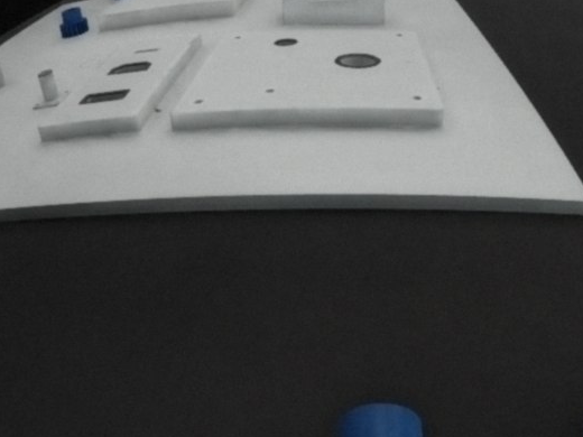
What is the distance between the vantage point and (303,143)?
7.90 inches

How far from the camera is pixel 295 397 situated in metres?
0.117

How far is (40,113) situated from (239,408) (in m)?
0.211

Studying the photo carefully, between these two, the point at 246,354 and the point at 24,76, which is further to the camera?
the point at 24,76

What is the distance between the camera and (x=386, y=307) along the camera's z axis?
0.453ft

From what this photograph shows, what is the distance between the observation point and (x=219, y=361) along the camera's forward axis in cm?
12.8

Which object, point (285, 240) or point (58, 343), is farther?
point (285, 240)

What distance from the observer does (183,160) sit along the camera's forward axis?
198 mm

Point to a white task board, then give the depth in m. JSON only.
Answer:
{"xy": [170, 89], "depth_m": 0.258}

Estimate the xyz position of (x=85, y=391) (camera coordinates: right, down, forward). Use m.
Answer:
(-0.053, 0.042, 0.123)

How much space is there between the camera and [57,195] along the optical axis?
0.188 metres

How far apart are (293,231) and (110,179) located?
0.075m

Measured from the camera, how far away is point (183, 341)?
134 millimetres

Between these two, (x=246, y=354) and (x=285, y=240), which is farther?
(x=285, y=240)

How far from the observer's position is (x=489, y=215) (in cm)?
16.8

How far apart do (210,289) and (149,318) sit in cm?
1.9

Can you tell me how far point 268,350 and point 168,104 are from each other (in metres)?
0.152

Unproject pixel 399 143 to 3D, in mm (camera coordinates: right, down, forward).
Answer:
(40, -29, 197)
